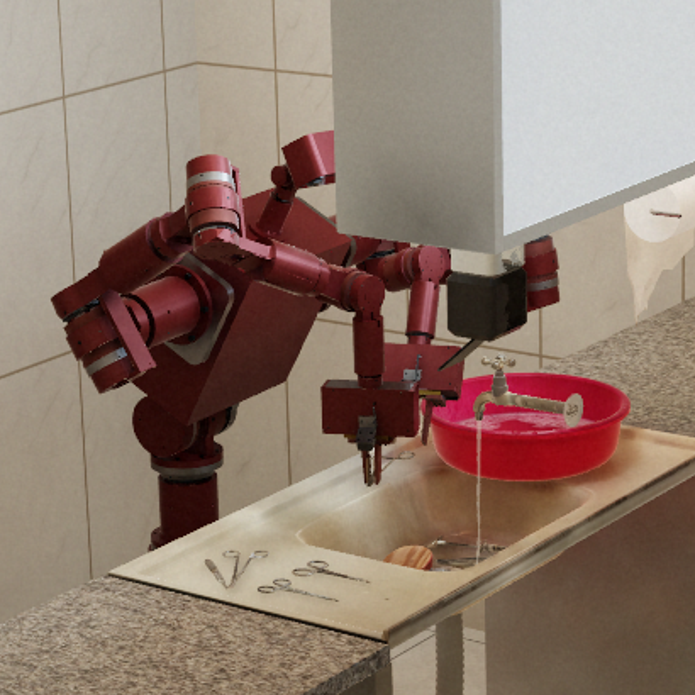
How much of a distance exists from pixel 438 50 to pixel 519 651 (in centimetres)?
177.1

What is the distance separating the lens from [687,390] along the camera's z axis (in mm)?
4782

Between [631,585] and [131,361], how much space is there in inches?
41.92

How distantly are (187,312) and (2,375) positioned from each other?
1640 mm

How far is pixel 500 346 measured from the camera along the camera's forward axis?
5874 mm

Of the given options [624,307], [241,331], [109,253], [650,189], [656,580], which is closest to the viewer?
[650,189]

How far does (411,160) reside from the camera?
132.35 inches

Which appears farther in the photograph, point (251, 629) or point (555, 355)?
point (555, 355)

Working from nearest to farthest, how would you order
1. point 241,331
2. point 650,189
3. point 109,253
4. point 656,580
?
1. point 650,189
2. point 109,253
3. point 241,331
4. point 656,580

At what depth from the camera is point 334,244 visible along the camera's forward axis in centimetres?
442.3

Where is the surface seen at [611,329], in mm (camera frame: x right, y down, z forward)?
(551, -37, 5699)

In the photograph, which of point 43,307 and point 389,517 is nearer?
point 389,517

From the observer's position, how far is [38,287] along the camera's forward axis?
583.2 centimetres

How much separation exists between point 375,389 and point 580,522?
0.369m

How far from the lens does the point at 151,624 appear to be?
3.787 meters

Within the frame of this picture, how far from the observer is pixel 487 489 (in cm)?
441.4

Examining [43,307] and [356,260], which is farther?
[43,307]

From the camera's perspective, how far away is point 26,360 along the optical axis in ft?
19.137

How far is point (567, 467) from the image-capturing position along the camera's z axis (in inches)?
170.56

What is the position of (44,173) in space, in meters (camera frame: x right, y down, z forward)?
(-0.646, -0.371, 5.799)

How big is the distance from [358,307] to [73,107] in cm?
197.7

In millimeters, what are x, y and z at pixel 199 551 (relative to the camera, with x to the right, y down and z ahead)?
(-223, 307, 4082)

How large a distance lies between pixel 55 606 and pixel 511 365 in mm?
771
